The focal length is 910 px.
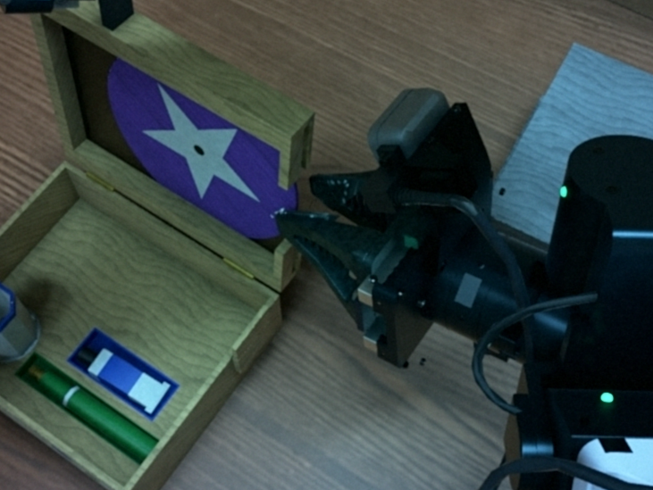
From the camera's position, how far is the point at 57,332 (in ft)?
1.999

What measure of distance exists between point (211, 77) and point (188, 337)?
0.207 meters

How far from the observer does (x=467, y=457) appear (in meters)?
0.584

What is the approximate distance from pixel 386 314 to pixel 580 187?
119 mm

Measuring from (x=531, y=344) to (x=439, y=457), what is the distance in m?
0.177

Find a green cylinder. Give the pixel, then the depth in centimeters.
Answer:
(108, 424), 57.5 centimeters

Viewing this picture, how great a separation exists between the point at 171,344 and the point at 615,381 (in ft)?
1.004

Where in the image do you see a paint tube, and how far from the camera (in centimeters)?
[128,384], 58.9 centimeters

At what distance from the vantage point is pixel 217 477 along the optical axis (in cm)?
57.8

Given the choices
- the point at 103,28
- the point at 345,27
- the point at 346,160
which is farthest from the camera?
the point at 345,27

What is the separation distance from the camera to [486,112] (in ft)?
2.316

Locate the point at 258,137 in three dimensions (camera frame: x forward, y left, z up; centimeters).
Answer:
(46.6, 3.5, 5.5)

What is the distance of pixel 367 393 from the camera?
60.4 cm

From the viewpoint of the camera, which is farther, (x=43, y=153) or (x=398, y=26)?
(x=398, y=26)

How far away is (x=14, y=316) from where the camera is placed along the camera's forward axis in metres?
0.569

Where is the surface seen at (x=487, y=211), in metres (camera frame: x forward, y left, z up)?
(0.503, -0.089, 0.019)

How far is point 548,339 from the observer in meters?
0.430

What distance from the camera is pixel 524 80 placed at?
72.0 centimetres

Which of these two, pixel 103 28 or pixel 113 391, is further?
pixel 113 391
